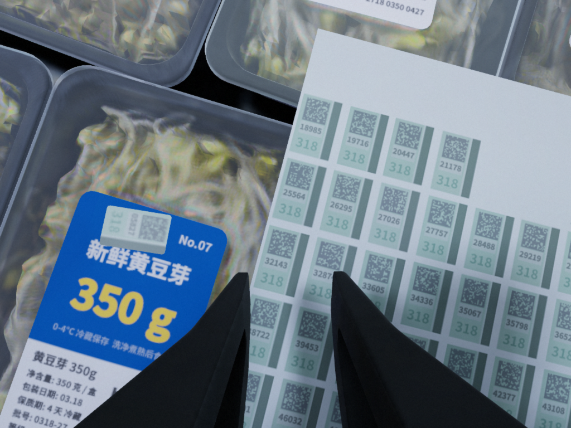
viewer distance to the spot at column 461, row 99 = 17.9 cm
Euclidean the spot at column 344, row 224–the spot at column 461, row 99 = 7.1 cm
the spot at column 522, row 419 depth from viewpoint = 16.6 cm
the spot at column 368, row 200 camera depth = 17.3 cm
